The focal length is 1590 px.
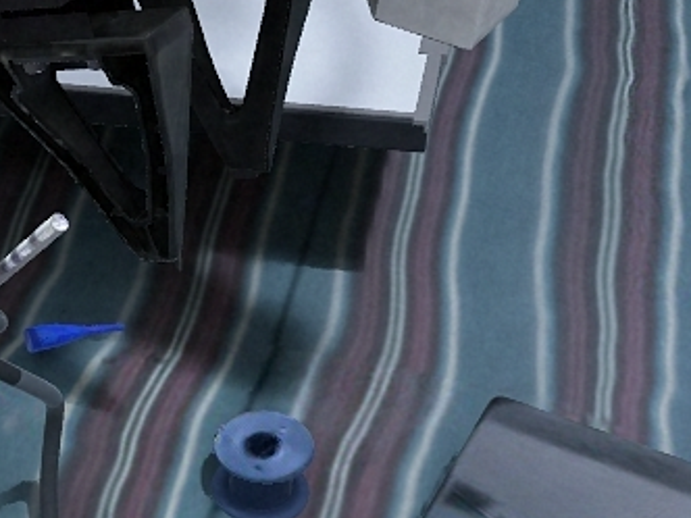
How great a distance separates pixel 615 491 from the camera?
0.459 metres

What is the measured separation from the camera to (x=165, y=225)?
1.428ft

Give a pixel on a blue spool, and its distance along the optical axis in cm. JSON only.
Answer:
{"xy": [250, 458], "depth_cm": 47.2}

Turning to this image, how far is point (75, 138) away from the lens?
42.6 cm

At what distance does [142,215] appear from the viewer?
1.428 feet

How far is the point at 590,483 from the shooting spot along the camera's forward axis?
0.461 metres

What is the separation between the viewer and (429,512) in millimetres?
445

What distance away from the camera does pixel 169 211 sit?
1.392 feet

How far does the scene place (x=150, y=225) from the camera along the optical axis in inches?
17.15
